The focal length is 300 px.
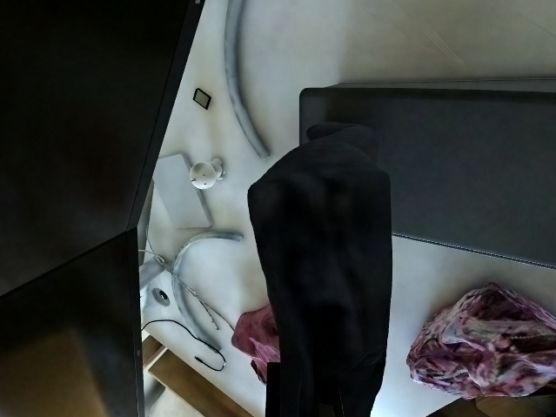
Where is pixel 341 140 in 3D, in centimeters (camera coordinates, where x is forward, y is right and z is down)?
(13.2, 2.8, -3.0)

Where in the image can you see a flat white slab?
(174, 192)

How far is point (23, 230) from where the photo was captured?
267 millimetres

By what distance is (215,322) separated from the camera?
78.7 cm

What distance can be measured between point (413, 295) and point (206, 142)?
446 mm

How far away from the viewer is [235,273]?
674mm

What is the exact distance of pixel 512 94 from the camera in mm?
233

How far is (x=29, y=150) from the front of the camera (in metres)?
0.218

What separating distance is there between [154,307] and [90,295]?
53.4 centimetres

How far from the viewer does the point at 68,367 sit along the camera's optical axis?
0.434 m

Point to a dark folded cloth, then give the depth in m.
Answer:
[340,317], 0.086 m

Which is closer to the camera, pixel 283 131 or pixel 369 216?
pixel 369 216

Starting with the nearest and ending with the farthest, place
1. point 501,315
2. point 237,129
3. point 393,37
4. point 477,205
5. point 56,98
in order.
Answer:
point 56,98 → point 477,205 → point 393,37 → point 501,315 → point 237,129

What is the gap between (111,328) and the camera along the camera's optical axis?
482 millimetres

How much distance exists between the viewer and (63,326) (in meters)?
0.392

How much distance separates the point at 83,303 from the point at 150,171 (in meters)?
0.207

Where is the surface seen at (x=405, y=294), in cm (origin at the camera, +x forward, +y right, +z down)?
(50.3, 21.3, 14.4)

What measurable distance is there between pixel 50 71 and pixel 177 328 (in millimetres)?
839

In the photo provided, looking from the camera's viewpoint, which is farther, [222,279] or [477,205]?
[222,279]
